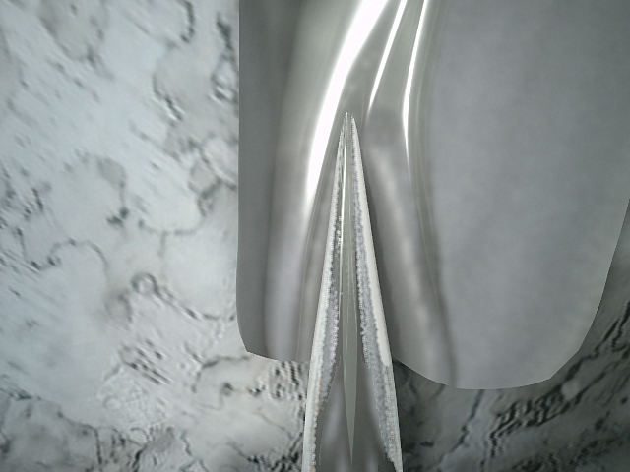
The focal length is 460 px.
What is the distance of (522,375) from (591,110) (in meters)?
0.04

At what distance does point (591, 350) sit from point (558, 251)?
34mm

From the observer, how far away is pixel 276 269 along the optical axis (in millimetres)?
73

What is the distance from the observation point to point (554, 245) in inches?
2.71

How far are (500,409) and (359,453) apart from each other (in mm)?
39

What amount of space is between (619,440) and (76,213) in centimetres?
11.9

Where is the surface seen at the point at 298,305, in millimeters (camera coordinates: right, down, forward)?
(-3, 11, 74)

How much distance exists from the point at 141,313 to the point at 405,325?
0.170ft

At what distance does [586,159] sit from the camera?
66 millimetres

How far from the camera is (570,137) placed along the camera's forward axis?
63mm

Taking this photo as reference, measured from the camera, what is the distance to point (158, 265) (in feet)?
0.29

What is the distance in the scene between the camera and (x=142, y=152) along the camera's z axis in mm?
79

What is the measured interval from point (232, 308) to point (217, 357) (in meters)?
0.01

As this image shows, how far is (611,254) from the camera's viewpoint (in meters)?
0.08

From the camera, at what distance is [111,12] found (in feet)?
0.23

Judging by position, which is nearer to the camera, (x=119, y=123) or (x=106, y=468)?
(x=119, y=123)

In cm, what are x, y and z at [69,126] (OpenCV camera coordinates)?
(-4.1, -1.8, 7.8)

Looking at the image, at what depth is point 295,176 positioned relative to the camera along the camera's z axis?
0.217ft

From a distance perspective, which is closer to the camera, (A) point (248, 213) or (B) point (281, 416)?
(A) point (248, 213)

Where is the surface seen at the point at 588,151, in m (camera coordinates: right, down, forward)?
(0.039, -0.012, 0.065)

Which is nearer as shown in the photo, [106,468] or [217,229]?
[217,229]
